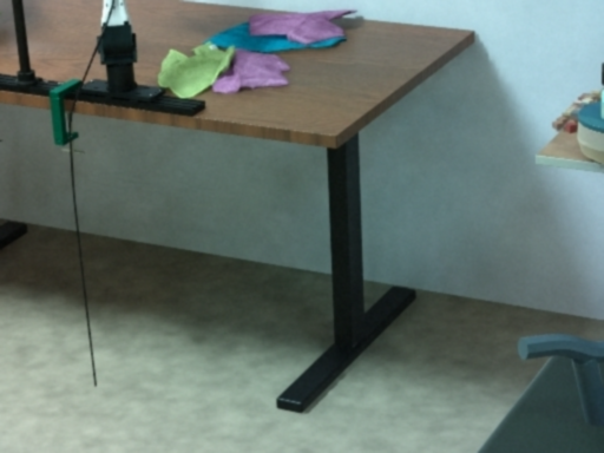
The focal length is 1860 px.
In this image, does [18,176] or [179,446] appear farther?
[18,176]

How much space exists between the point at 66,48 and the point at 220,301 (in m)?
0.815

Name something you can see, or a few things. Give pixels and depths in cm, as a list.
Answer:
- purple cloth [314,23]: 460.1 cm
- green cloth [204,69]: 439.1 cm

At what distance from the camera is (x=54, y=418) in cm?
440.8

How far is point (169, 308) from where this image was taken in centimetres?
494.0

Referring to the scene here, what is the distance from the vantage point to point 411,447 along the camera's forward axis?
4210mm

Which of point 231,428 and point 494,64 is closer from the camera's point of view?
point 231,428

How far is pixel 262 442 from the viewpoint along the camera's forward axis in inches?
167.65

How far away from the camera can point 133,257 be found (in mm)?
5257

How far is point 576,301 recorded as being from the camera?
4782 millimetres

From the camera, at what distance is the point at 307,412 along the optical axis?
438.3cm

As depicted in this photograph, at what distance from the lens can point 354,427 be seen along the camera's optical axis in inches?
169.53

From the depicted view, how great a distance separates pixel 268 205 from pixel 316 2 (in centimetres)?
61.9

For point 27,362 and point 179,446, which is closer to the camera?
point 179,446

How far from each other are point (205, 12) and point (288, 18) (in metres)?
0.295

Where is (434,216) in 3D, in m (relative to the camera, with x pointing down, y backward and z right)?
(-0.026, -4.880, 0.349)

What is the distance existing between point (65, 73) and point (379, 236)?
1.021 meters

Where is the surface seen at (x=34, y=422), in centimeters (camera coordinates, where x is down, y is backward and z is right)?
(46.5, -439.1, -63.2)
